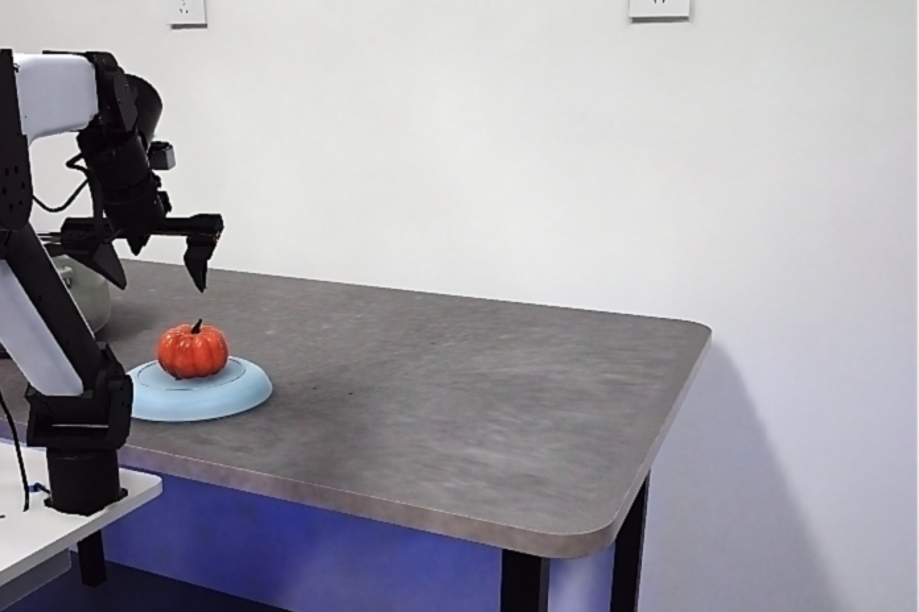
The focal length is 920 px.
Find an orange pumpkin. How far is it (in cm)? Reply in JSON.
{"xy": [193, 352], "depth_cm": 108.7}
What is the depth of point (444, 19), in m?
1.488
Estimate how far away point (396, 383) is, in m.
1.181
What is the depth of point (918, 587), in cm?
144.5
